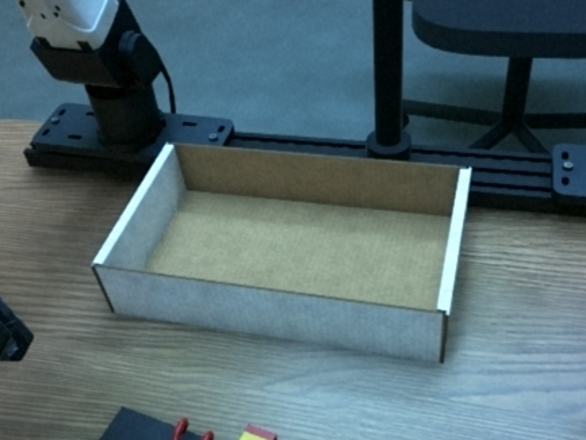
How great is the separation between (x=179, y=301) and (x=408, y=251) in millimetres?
200

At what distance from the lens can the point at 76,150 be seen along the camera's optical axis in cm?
71.4

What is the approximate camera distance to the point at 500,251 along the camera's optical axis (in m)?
0.605

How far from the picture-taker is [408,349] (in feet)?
1.723

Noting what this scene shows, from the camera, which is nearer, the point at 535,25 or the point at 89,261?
the point at 89,261

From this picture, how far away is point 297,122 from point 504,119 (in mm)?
591

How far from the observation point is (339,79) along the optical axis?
2.200 meters

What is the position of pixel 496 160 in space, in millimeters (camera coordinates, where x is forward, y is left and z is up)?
(656, -186, 54)

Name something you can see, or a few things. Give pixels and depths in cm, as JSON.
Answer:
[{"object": "box", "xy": [233, 259], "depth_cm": 62.6}]

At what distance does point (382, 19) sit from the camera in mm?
575

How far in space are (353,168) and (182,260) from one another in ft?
0.568

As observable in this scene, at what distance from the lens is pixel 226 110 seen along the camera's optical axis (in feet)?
7.023

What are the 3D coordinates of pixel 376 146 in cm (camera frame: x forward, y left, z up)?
(65.7, -7.7, 6.7)

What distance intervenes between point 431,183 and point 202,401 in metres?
0.268

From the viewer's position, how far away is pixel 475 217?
0.638 meters

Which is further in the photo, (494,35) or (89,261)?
(494,35)

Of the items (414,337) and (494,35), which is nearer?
(414,337)

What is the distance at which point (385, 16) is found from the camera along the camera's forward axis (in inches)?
22.55
